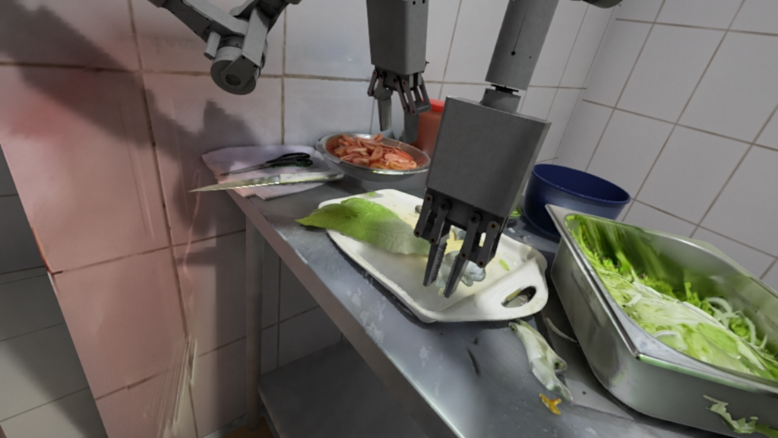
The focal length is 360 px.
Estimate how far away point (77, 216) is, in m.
0.62
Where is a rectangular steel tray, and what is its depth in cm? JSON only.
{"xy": [621, 363], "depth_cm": 35.4}
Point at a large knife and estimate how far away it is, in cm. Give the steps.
Position in the image: (315, 178)
Edges: (196, 188), (343, 173)
Span in pixels = √((343 − 196)² + (188 − 173)²) = 148 px
True span ≈ 26.7 cm
Depth = focal length × true span / span in pixels = 360 × 26.7 / 148 = 64.9 cm
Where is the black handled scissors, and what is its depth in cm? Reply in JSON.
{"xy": [289, 161], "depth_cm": 76.0}
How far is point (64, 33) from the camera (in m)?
0.51
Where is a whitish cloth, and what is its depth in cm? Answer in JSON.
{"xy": [239, 158], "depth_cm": 74.3}
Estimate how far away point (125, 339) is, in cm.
78.2
